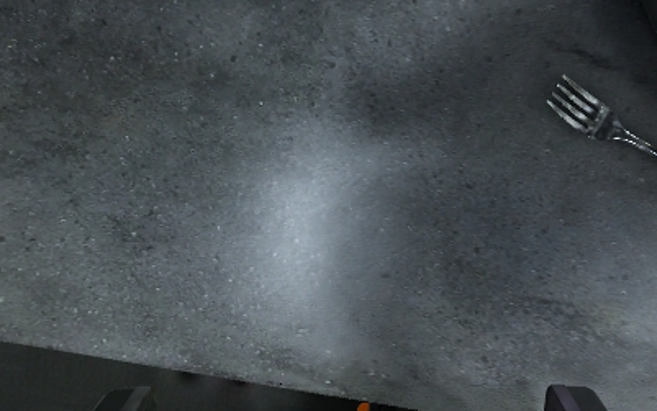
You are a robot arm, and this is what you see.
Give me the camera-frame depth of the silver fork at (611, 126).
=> approximately 33.2 cm
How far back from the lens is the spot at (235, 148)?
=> approximately 37.0 cm
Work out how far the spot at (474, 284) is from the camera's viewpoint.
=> approximately 36.2 cm
